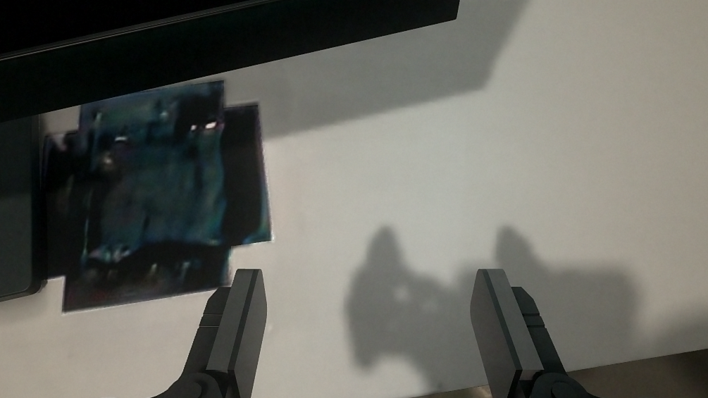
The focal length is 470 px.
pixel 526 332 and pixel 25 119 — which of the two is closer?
pixel 526 332

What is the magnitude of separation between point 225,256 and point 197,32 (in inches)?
6.72

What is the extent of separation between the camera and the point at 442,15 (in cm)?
17.7

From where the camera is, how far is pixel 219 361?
11.1 cm

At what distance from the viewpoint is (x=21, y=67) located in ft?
0.491

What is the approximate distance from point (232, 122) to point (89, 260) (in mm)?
129

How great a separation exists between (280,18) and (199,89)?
0.200m

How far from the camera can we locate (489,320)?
0.130m

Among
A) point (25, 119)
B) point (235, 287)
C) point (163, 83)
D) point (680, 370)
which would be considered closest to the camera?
point (235, 287)

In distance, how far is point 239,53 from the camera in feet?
0.549

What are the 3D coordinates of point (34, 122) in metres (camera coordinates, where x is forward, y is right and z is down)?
(0.320, -0.220, -0.052)

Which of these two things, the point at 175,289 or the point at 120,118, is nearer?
the point at 175,289

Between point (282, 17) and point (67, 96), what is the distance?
0.081 meters

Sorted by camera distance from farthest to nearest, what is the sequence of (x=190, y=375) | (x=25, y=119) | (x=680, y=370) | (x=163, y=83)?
(x=680, y=370), (x=25, y=119), (x=163, y=83), (x=190, y=375)

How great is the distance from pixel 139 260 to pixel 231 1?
0.656ft

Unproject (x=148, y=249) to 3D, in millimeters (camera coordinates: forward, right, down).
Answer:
(297, -131, 32)

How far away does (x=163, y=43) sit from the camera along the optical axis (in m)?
0.156

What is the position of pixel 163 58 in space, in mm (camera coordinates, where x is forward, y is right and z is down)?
(161, -66, -48)

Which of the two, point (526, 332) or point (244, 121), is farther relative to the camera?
point (244, 121)

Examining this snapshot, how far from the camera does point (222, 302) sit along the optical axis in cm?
13.2

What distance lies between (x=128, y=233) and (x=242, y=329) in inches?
8.52

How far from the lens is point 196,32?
0.156 m

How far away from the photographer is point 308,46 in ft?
0.568
